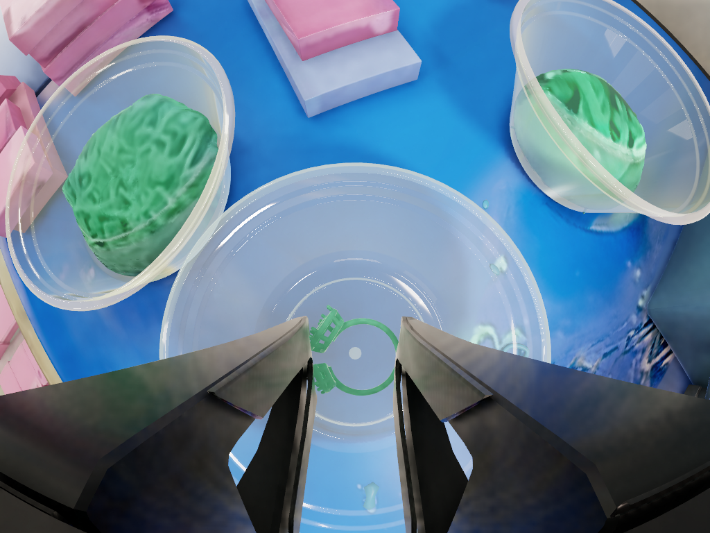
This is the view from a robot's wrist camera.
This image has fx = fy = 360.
The pale blue block located at 384,69 and the pink rectangular block located at 80,15: distance, in cm? Round it.
21 centimetres

The green wax located at 577,96 and the spot at pixel 48,471: distance, in cm? Round it.
21 centimetres

The spot at pixel 1,82 and the spot at pixel 449,69: distance, in cm? Round it.
34 centimetres

The spot at pixel 327,35 and the spot at pixel 353,86: distance, in cm? Round it.
3 centimetres

